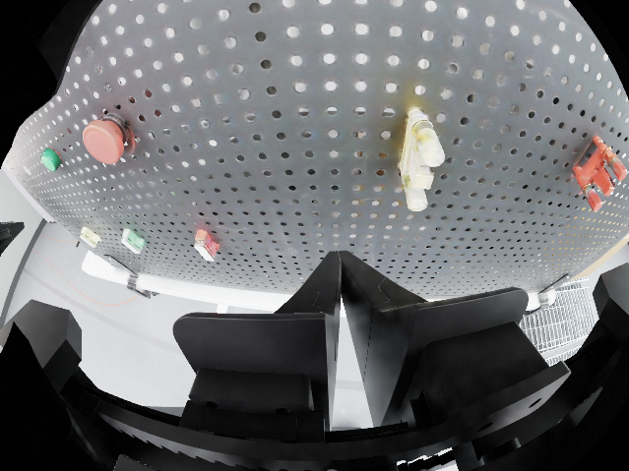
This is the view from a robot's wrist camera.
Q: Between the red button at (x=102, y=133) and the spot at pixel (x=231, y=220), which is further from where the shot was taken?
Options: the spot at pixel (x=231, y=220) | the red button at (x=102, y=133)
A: the spot at pixel (x=231, y=220)
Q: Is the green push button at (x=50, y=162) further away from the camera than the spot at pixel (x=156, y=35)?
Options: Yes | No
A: Yes
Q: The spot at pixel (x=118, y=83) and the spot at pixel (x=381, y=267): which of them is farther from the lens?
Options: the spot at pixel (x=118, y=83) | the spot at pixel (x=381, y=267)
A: the spot at pixel (x=381, y=267)
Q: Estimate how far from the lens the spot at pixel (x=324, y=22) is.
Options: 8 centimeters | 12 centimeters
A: 8 centimeters
